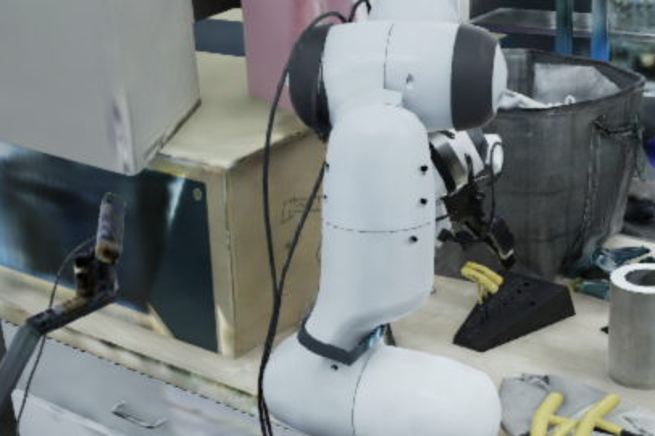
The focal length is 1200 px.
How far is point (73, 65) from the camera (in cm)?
173.7
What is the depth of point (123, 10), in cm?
167.0
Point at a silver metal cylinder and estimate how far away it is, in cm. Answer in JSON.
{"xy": [649, 323], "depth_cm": 165.9}
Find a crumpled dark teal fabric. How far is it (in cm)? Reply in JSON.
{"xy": [610, 262], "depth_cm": 199.3}
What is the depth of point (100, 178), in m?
1.96
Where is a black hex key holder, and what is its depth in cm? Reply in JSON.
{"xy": [526, 315], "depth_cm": 188.3}
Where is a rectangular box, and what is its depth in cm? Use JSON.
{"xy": [4, 10], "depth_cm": 181.0}
